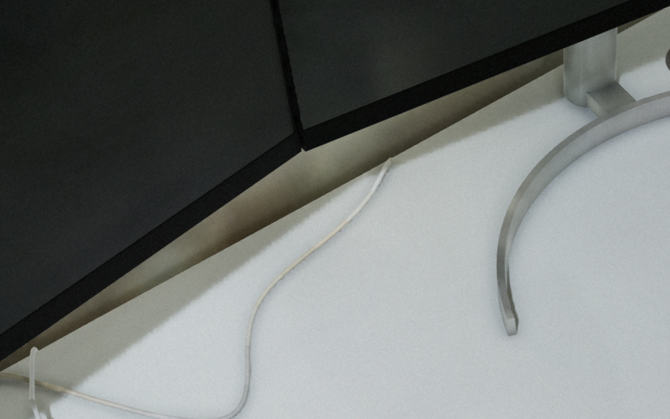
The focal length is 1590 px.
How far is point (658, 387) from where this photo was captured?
1.137 meters

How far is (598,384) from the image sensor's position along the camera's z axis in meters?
1.145

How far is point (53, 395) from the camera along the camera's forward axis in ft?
3.933

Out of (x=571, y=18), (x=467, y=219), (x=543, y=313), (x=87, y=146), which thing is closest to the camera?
(x=87, y=146)

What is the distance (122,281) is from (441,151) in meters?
0.291

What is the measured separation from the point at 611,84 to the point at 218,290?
1.251 ft

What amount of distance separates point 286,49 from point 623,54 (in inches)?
19.21

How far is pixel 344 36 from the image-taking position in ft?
3.401

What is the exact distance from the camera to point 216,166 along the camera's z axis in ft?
3.373

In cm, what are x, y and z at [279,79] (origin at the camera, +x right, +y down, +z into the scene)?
(-3.6, -8.4, 103.6)

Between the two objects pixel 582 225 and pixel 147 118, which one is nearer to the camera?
pixel 147 118

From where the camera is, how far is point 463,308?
121.5cm

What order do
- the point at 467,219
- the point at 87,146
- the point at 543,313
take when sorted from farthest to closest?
the point at 467,219 > the point at 543,313 > the point at 87,146

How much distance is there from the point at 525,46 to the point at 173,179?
273mm

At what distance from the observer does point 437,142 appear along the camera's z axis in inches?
53.50

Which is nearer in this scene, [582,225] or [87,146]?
[87,146]

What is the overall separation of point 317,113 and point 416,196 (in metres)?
0.266

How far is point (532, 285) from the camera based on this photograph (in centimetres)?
122.4

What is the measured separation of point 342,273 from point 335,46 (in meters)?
0.269

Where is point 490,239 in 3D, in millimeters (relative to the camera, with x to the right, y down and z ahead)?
(124, 24, 1265)

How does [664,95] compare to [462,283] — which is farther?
[664,95]

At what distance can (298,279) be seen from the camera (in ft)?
4.127

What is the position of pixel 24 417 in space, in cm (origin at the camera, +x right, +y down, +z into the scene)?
(-23.2, 15.5, 118.6)
